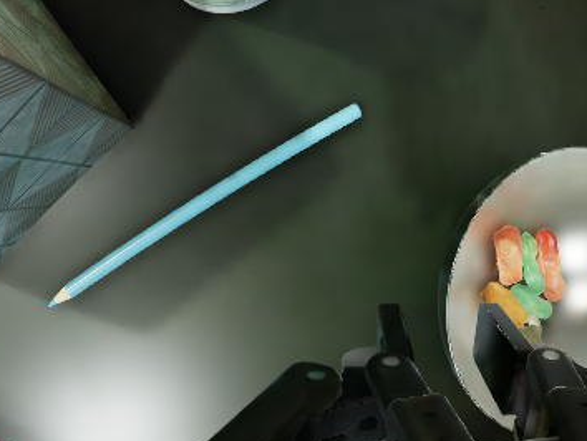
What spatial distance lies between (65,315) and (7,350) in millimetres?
42

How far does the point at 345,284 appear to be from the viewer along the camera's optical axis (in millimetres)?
231

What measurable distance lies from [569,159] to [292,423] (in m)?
0.165

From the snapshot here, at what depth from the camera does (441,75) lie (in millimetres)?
228

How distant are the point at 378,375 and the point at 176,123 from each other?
0.518 ft

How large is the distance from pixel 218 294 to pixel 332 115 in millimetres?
98

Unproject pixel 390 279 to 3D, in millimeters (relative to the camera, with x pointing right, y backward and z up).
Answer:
(46, -231, -28)

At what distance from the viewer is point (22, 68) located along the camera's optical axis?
10.7cm

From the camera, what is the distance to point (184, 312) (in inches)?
8.99

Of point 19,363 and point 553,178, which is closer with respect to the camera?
point 553,178

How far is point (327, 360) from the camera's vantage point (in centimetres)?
23.2

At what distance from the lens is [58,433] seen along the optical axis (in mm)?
228

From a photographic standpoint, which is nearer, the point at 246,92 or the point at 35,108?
the point at 35,108

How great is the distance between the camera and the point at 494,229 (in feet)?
0.735

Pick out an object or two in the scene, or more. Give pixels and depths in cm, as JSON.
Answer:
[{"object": "blue pencil", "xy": [126, 252], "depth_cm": 21.9}, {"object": "red-orange gummy sweet", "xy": [546, 257], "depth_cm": 22.5}]

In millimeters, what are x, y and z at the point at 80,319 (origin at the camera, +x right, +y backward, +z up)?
(-105, -226, -46)

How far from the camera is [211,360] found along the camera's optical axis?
9.04 inches

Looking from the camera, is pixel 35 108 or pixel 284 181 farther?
pixel 284 181
